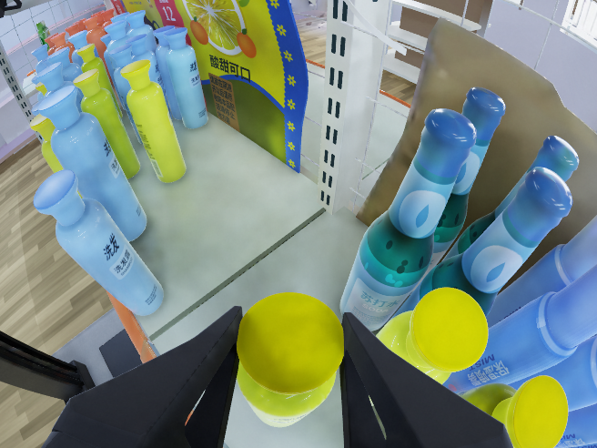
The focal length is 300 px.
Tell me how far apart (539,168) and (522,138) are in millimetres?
93

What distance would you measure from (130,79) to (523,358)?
18.19 inches

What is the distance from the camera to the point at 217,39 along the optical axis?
1.238 ft

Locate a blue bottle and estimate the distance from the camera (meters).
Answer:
[112,265], 0.219 meters

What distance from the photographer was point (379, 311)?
24.6 cm

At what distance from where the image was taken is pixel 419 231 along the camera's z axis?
0.563 ft

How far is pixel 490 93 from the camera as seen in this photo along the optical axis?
15.1 cm

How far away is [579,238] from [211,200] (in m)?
0.416

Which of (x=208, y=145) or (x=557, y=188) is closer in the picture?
(x=557, y=188)

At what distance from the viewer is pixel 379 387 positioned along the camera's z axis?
60 mm

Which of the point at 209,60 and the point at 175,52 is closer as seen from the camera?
the point at 175,52

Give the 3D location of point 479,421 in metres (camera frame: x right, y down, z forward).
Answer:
(0.034, 0.036, 0.040)

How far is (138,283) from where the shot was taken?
0.259 meters

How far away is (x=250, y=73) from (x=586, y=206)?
415 mm

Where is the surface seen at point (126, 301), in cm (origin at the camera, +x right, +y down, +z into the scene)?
(-17.5, 8.0, 26.3)

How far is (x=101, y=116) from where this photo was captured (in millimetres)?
336

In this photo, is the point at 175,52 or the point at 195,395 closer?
the point at 195,395

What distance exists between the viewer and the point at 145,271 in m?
0.271

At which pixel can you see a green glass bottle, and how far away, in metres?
[400, 262], 0.189 metres

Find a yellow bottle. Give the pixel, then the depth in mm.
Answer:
(162, 141), 369 mm
